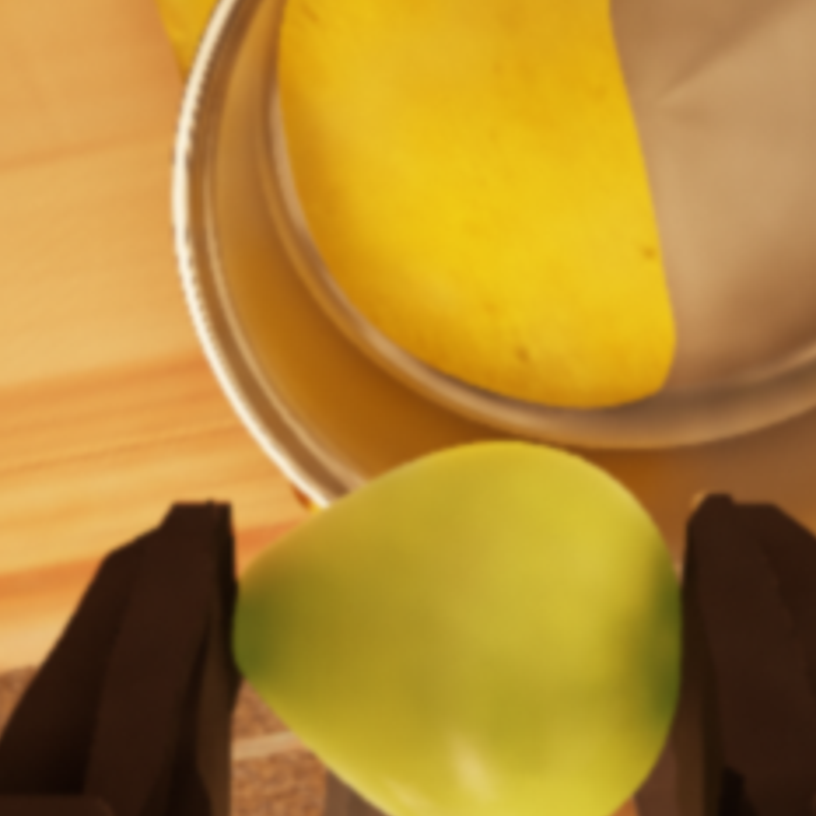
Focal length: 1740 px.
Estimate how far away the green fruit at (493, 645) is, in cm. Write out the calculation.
Real size ≈ 3.4 cm
Endpoints: (345, 497), (637, 789)
Size in the image = √((637 − 345)² + (789 − 497)²) = 413 px
Distance from the camera = focal length × real size ÷ size in the image = 1740 × 3.4 ÷ 413 = 14.3 cm
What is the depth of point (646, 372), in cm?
21.7
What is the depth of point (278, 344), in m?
0.192
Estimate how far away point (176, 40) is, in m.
0.194
